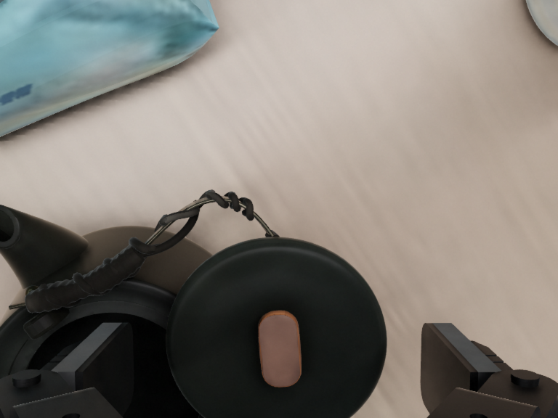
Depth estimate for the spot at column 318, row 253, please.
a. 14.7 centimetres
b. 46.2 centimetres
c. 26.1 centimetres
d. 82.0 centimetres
a
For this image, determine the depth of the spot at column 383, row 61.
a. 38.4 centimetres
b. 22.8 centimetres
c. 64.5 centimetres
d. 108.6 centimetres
b
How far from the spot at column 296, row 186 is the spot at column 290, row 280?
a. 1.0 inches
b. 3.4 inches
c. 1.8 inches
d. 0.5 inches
b
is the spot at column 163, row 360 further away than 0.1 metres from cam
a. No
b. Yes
b
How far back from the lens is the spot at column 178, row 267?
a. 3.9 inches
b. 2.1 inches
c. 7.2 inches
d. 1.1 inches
c
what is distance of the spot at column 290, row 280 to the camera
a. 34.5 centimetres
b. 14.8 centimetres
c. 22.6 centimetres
b
